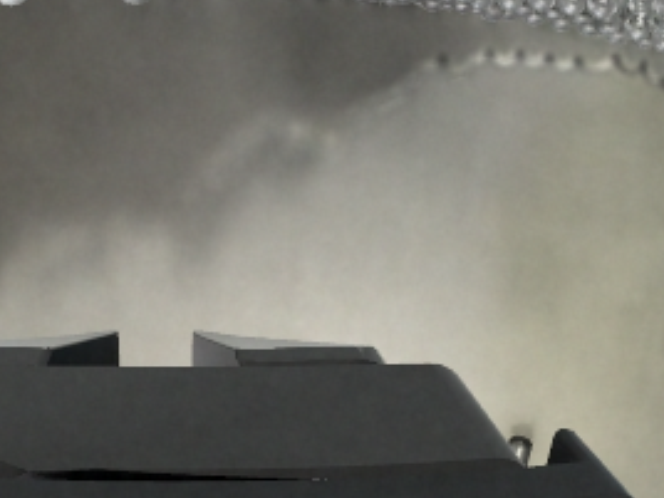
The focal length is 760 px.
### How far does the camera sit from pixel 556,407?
28.8 centimeters.

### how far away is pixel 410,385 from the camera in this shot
8.6 centimeters.

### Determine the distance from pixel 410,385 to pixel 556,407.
22.3 centimeters.

